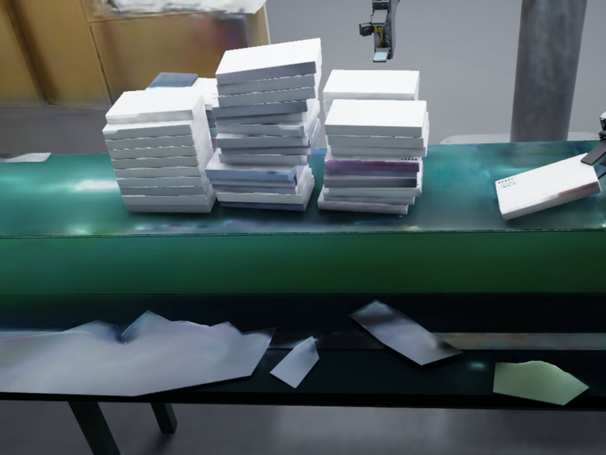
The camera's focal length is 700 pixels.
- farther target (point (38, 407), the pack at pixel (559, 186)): point (38, 407)
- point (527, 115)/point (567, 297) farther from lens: point (527, 115)
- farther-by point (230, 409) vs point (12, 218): 1.4 ft
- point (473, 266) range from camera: 4.5 ft
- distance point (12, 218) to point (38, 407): 2.5 ft
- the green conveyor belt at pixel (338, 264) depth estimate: 4.6 ft
